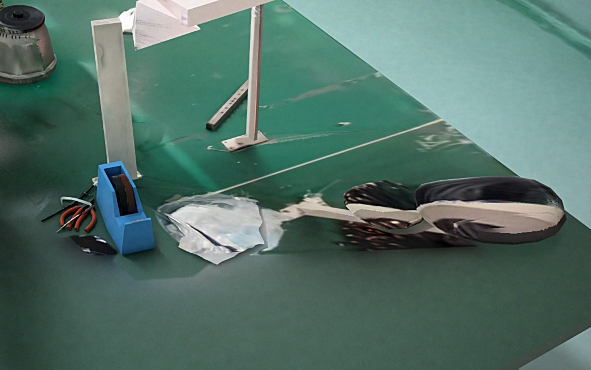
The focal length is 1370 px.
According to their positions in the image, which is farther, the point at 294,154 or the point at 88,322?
the point at 294,154

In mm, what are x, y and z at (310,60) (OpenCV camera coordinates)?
(36, -303, 3347)

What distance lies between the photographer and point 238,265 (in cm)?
267.1

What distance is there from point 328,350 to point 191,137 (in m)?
0.744

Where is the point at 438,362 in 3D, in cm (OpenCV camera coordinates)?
(25.8, 32.0, 247.4)

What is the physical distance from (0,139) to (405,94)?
946 mm

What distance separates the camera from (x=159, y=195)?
9.350 ft

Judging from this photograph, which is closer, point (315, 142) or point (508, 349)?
point (508, 349)

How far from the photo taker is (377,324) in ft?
8.367

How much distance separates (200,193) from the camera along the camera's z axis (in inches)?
112.73

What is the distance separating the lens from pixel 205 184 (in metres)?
2.892

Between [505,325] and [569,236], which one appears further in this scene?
[569,236]

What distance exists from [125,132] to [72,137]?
0.778 ft

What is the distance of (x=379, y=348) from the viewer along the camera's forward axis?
2.495 m

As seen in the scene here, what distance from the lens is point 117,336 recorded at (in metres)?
2.483

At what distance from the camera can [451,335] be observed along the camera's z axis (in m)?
2.538

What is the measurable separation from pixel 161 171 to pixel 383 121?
0.546 meters
